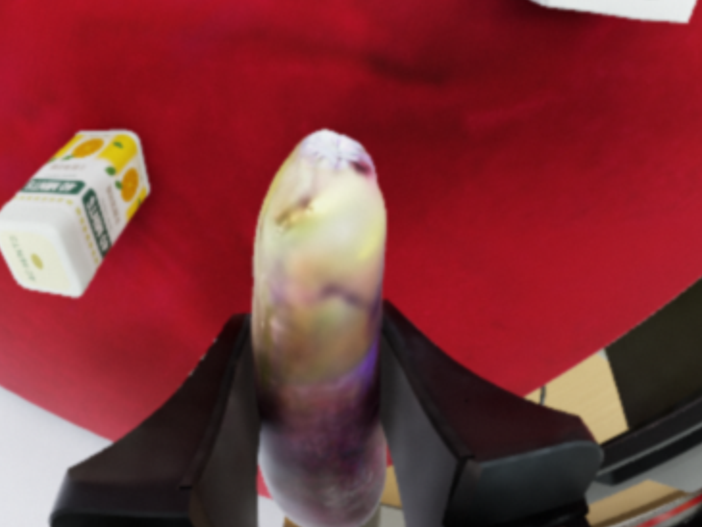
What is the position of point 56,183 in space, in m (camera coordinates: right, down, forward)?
(-0.130, -0.036, 0.165)

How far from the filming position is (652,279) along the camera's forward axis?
0.805 feet

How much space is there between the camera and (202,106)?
193 mm

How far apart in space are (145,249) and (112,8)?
0.148 meters

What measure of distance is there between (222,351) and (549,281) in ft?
0.720

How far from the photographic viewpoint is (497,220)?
0.227 m

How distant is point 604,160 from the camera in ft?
0.641

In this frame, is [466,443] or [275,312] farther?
[275,312]

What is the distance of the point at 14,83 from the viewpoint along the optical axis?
181 mm

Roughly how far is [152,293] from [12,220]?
0.146 m

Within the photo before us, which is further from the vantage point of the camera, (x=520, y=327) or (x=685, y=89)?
(x=520, y=327)

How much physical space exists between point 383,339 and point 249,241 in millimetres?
167

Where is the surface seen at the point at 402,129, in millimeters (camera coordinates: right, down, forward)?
(24, -61, 197)

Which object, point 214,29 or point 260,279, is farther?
point 214,29

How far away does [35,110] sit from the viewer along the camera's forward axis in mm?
193

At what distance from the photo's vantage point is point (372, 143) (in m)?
0.203

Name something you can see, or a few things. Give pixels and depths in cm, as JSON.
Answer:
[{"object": "eggplant", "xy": [341, 437], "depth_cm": 10.1}]

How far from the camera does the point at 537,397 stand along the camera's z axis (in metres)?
1.712
